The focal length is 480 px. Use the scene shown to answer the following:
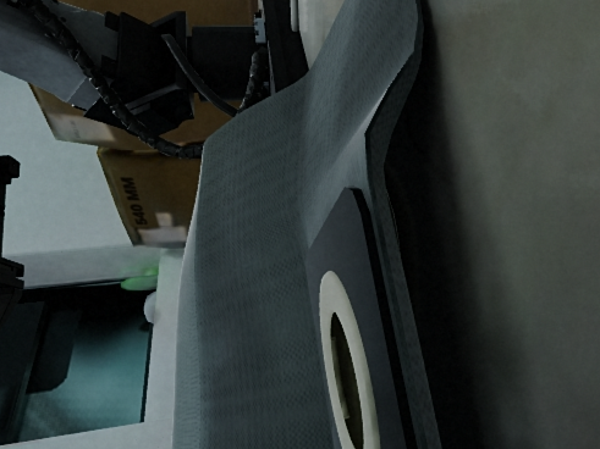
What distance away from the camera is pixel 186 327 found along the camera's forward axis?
275 millimetres

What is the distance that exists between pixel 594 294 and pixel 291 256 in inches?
5.95

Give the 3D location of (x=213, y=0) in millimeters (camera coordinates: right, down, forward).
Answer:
(-233, -620, 1354)

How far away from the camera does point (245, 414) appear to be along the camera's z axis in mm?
212

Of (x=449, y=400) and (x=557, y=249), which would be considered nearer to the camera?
(x=557, y=249)

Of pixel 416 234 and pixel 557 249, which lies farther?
pixel 416 234

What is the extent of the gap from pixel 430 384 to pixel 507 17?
0.331ft

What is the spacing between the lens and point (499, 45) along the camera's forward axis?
8.2 centimetres

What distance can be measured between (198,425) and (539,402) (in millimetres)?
197

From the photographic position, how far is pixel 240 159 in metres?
0.245

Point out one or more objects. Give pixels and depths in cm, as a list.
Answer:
- grey bent sheet (278,228): 21.3 cm

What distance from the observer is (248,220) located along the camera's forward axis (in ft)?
0.745

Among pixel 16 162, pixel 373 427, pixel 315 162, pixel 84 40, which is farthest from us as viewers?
pixel 16 162

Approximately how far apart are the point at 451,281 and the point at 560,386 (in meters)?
0.043

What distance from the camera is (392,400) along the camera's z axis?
0.091 m

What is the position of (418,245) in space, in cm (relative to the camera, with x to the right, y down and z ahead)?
(3.5, 0.6, 13.7)

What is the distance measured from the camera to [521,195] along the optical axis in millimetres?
79

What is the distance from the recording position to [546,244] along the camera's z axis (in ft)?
0.239
